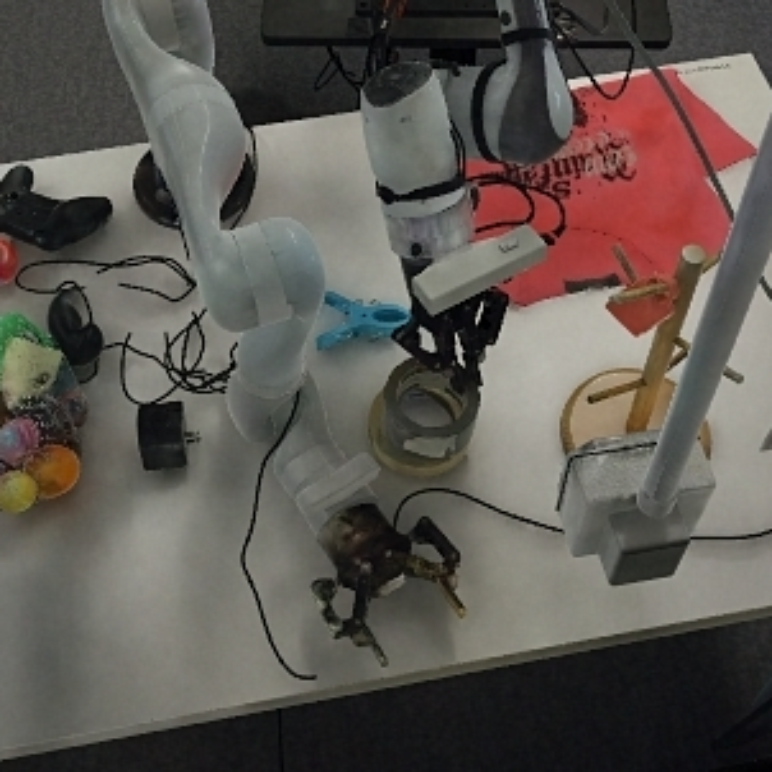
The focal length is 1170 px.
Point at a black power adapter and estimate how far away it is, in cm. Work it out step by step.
Position in the image: (169, 430)
Edge pixels: (164, 401), (171, 467)
Apparent size = sqrt((171 - 164)**2 + (467 - 401)**2) = 66 px
Actual size ~ 7.3 cm
Distance from the camera = focal length * actual size / apparent size = 1170 * 7.3 / 66 = 129.4 cm
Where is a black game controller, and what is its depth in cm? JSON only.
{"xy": [34, 228], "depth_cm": 146.8}
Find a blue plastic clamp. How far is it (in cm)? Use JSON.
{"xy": [366, 315], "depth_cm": 140.2}
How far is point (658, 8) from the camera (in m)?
1.725
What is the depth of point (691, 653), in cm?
188.7
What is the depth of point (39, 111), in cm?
266.7
